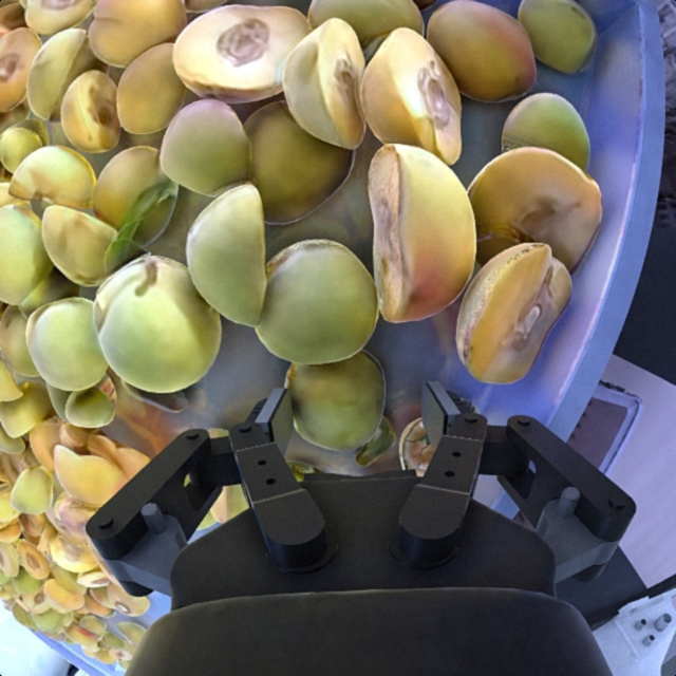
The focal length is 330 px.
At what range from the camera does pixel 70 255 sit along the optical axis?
12.0 cm

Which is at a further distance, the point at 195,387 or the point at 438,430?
the point at 195,387

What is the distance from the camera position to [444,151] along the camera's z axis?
0.114 meters

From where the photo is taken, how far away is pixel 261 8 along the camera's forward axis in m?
0.103

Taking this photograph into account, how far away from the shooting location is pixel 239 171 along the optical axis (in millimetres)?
122

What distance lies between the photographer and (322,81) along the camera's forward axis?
3.52 inches

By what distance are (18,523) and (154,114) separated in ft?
1.589

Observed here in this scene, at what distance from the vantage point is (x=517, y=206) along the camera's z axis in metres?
0.109

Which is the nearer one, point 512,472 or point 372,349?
point 512,472

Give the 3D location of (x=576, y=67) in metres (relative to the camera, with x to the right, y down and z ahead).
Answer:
(0.139, -0.159, 0.108)

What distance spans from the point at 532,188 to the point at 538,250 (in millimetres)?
31

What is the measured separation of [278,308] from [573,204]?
0.423 ft

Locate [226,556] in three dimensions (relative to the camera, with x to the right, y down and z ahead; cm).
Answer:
(-2.3, 4.5, 5.5)

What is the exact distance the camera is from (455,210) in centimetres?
9.8

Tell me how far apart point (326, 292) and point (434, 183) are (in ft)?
0.189

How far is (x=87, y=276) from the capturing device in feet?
0.432

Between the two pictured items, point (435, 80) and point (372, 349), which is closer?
point (435, 80)
